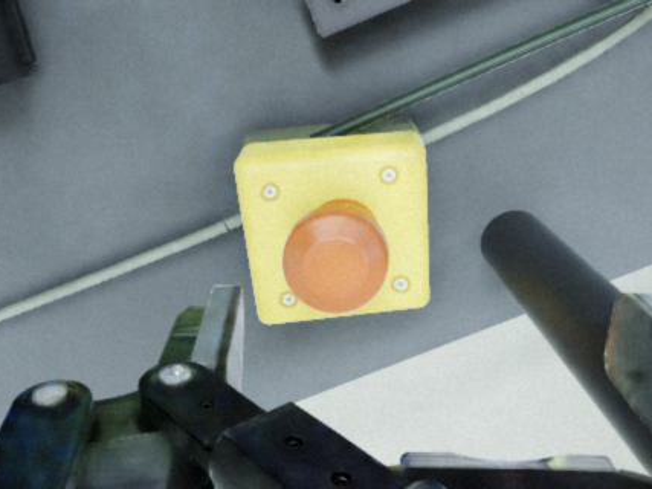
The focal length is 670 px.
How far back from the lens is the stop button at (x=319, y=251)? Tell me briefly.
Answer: The stop button at (x=319, y=251) sits about 9.0 inches away.
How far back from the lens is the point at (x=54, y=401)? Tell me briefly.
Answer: The point at (x=54, y=401) sits about 4.0 inches away.
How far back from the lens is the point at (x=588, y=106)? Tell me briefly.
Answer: The point at (x=588, y=106) sits about 12.1 inches away.
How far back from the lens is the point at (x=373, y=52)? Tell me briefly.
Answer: The point at (x=373, y=52) sits about 11.6 inches away.
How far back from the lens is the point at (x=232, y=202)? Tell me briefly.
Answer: The point at (x=232, y=202) sits about 12.4 inches away.
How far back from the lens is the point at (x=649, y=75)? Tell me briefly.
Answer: The point at (x=649, y=75) sits about 12.0 inches away.
